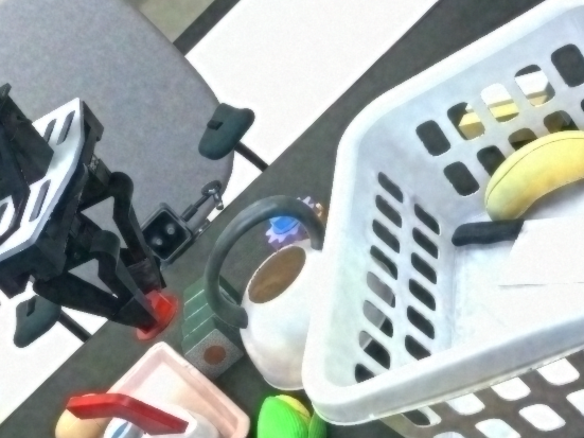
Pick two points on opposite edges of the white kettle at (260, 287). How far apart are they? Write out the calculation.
True size ≈ 12.4 cm
Endpoints: (252, 361), (271, 196)
Size in pixels = √((271 − 252)² + (361 − 196)²) = 166 px
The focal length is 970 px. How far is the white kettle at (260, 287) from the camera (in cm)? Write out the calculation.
Distance = focal length × true size / size in pixels = 970 × 12.4 / 166 = 72.5 cm
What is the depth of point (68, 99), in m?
1.55
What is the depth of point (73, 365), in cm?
101.8
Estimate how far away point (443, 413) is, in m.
0.50
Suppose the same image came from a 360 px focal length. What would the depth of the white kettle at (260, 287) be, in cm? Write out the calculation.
Distance = focal length × true size / size in pixels = 360 × 12.4 / 166 = 26.9 cm
